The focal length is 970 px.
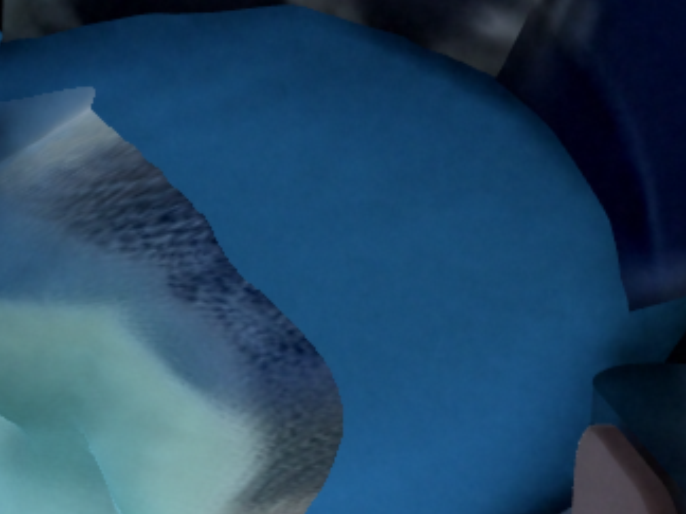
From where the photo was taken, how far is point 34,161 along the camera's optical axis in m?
0.143

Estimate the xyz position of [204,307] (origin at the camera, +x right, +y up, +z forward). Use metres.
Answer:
(-0.019, -0.007, 0.131)

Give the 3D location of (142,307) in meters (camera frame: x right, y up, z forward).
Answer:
(-0.028, -0.007, 0.134)

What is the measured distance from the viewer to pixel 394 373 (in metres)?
0.130

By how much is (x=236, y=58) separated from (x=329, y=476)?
62 millimetres

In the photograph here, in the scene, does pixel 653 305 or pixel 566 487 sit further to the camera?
pixel 566 487

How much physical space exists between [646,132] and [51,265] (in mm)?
82

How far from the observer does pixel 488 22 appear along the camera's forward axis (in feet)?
0.458

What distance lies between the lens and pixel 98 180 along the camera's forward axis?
13.8cm

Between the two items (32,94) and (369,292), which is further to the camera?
(32,94)

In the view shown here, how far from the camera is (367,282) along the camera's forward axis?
12.9 cm

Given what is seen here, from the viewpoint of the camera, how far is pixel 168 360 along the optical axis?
134mm

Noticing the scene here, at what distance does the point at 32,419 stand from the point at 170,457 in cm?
2.5

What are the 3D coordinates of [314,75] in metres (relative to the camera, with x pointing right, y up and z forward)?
(-0.004, 0.026, 0.138)

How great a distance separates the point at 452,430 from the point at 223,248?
0.040 meters

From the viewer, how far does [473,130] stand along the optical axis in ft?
0.428

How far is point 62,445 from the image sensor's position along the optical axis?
0.493ft

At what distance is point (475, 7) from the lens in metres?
0.140

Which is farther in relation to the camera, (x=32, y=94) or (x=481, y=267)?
(x=32, y=94)
